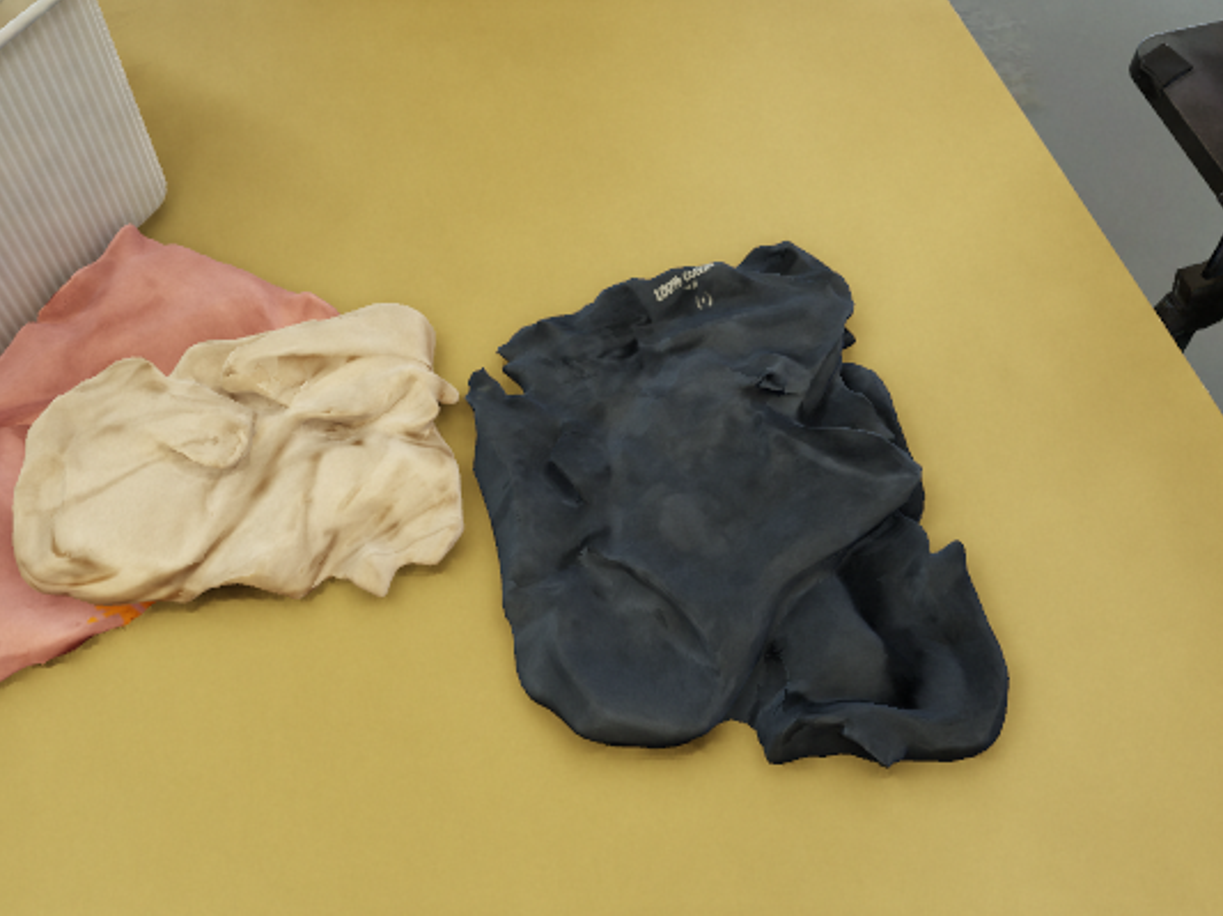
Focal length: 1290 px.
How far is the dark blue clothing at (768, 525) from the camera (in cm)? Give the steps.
Real size: about 20.7 cm
Edges: (503, 592), (924, 487)
Size in pixels = sqrt((924 - 503)^2 + (592 - 487)^2) = 434 px
Depth = focal length * real size / size in pixels = 1290 * 20.7 / 434 = 61.5 cm
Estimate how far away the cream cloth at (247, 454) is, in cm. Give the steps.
Real size: about 20.5 cm
Edges: (22, 463), (449, 447)
Size in pixels = sqrt((449 - 22)^2 + (463 - 447)^2) = 427 px
Depth = focal length * real size / size in pixels = 1290 * 20.5 / 427 = 61.9 cm
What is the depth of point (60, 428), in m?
0.64
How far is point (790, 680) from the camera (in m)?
0.58
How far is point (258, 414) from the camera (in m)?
0.65
